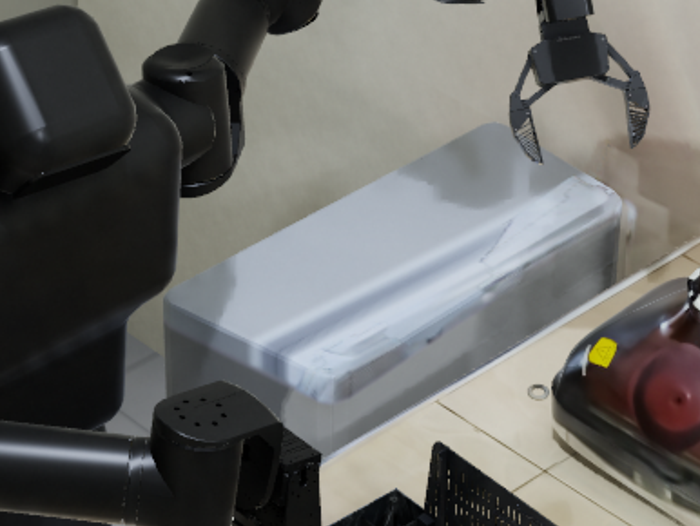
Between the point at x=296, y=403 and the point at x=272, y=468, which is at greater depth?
the point at x=296, y=403
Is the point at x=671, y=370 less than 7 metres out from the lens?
yep
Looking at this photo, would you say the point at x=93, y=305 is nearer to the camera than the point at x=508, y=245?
yep
